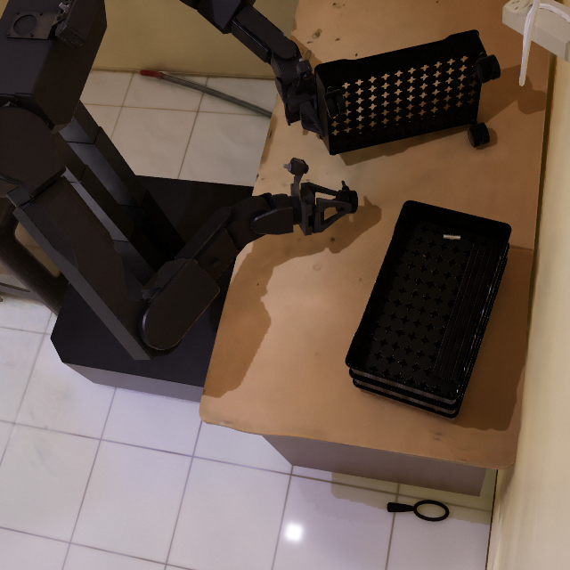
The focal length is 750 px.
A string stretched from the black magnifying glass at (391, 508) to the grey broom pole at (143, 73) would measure 1.74 m.
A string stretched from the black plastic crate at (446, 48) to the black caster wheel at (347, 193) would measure 0.33 m.
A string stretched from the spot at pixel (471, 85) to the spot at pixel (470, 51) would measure 0.08 m.
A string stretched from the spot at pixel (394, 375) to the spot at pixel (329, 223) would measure 0.32 m.
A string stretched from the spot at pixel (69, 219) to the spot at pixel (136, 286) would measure 0.94 m.
